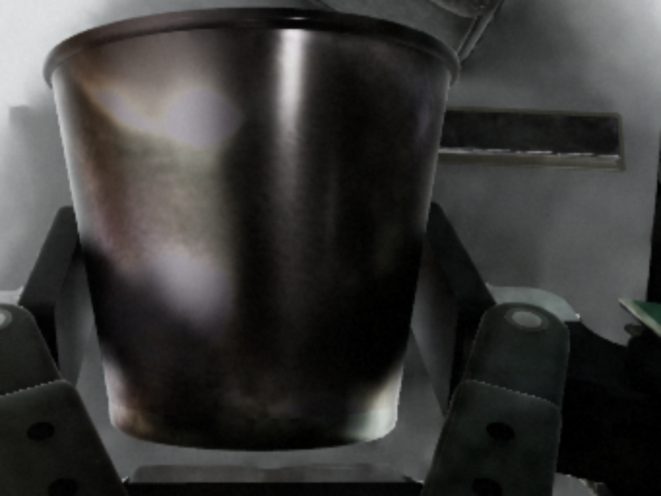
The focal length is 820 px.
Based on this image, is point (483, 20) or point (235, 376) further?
point (483, 20)

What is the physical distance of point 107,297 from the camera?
4.95 inches

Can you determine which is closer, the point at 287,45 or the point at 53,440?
the point at 53,440

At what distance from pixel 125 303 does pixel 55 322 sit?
11 millimetres

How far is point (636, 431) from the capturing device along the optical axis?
11.6 cm

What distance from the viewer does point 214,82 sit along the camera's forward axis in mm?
112

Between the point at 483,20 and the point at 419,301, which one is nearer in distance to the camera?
the point at 419,301

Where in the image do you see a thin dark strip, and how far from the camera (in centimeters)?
(572, 132), 18.9 centimeters

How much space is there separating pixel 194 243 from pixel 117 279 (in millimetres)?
16

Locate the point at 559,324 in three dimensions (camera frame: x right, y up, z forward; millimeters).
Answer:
(31, -10, 118)

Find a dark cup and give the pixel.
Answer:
(280, 159)

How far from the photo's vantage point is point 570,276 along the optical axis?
0.187 metres

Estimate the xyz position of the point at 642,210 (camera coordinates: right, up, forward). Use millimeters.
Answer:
(68, 9, 191)

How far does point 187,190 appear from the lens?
11.5 cm

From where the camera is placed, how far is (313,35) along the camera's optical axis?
11.4 cm

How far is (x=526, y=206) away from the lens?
0.189 m

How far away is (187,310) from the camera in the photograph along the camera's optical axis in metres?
0.118

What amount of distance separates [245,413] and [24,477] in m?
0.043
